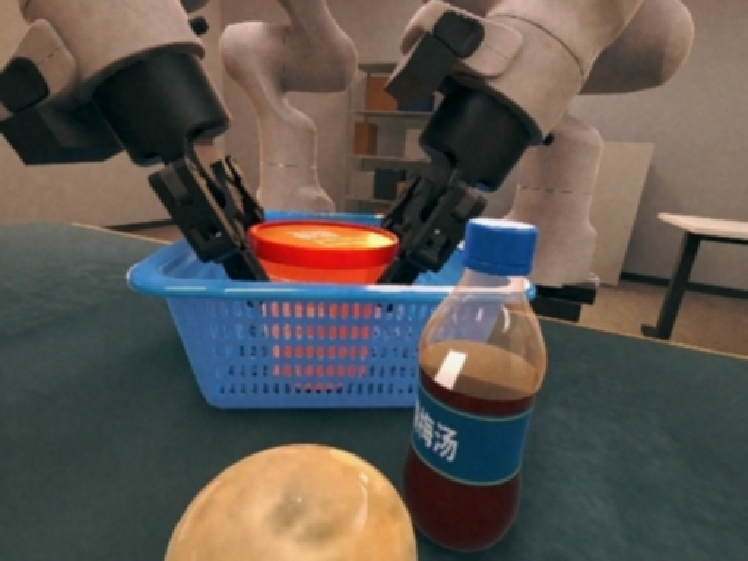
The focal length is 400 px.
Q: Depth estimate for the blue basket located at <221, 319>, please.
A: The blue basket located at <221, 319> appears at a camera distance of 251 millimetres.
Q: how wide is the bottle located at <475, 379>, more than 110 millimetres?
A: No
Q: Find the distance between the bottle located at <475, 379> and the camera.
A: The camera depth at the bottle located at <475, 379> is 165 millimetres.
Q: Estimate how far the bottle located at <475, 379> lies from the blue basket located at <221, 319> in the physical scene.
A: The direct distance between the blue basket located at <221, 319> and the bottle located at <475, 379> works out to 163 millimetres.
